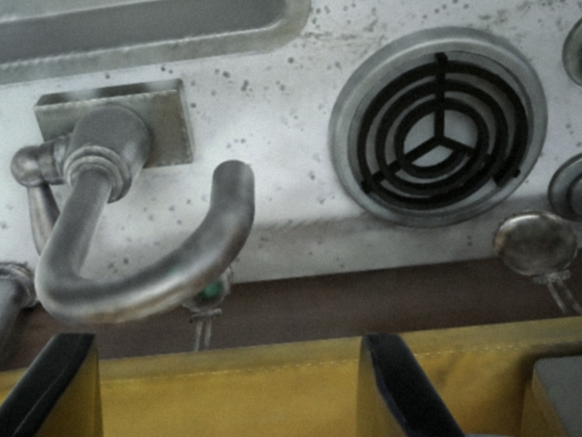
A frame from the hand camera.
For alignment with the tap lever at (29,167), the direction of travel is left.
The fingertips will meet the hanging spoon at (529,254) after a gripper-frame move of 16 cm to the right, 5 cm down and 25 cm forward.
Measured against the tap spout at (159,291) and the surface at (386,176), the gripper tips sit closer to the tap spout at (159,291).
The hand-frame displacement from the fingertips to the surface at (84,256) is 7 cm to the left, 3 cm down and 17 cm forward.
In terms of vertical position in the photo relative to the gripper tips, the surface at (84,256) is further up.
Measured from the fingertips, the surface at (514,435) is 12 cm away.
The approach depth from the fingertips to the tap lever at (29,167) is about 26 cm.
